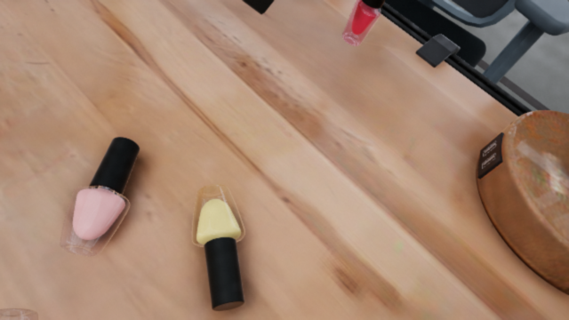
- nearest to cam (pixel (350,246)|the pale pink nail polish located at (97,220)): the pale pink nail polish located at (97,220)
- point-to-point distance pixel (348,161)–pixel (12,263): 192 millimetres
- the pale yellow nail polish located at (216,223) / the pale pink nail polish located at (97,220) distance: 54 millimetres
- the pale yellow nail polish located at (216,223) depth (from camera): 179 millimetres
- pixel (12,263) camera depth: 165 millimetres
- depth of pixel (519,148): 242 millimetres
